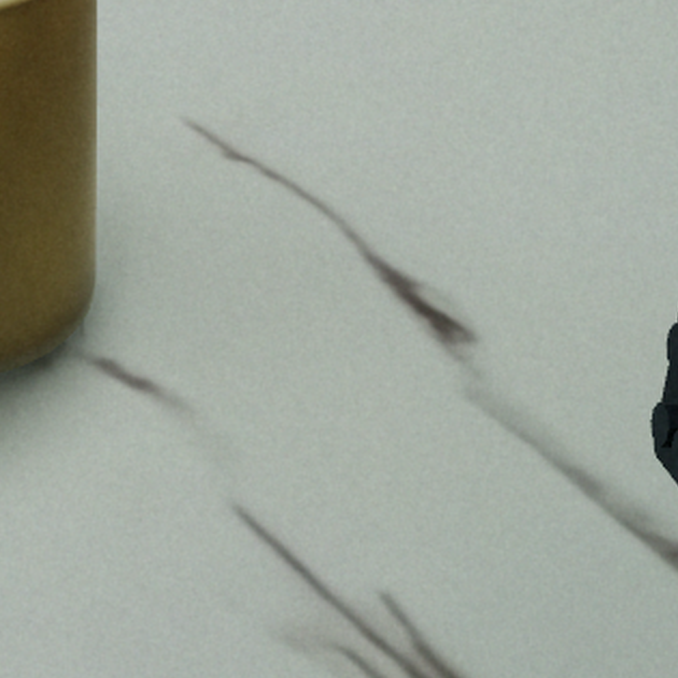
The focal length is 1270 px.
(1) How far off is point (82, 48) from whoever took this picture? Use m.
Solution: ~0.185 m
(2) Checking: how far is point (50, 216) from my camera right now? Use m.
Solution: ~0.198 m
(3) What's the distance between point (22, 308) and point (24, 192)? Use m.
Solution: ~0.025 m
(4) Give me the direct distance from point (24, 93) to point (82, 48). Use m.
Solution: ~0.013 m
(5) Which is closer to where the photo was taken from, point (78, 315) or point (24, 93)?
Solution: point (24, 93)
